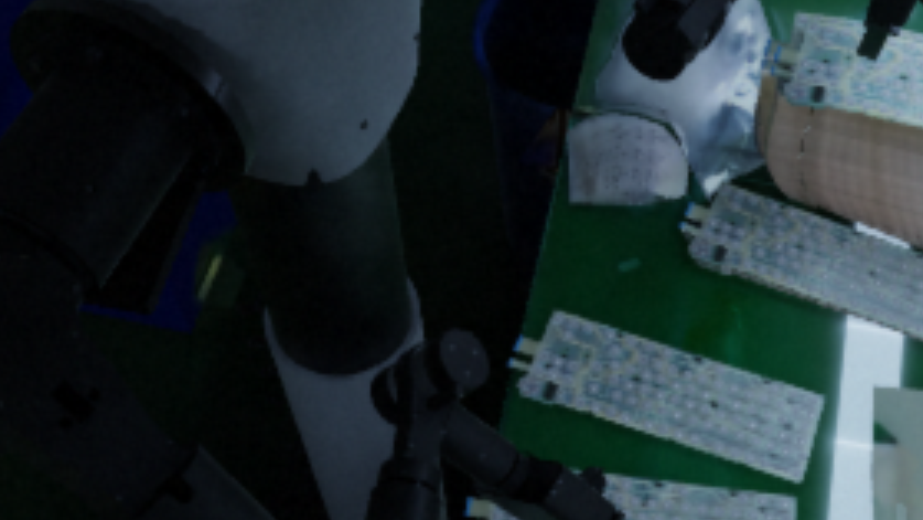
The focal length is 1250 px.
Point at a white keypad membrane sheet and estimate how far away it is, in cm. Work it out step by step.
Location: (600, 365)
Edge pixels: (516, 345), (813, 439)
Size in pixels = sqrt((813 - 516)^2 + (439 - 345)^2) = 312 px
True size: about 37.4 cm
Depth = focal length * true size / size in pixels = 1250 * 37.4 / 312 = 149.8 cm
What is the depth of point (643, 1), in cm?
127.7
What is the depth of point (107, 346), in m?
2.329
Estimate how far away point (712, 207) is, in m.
1.616
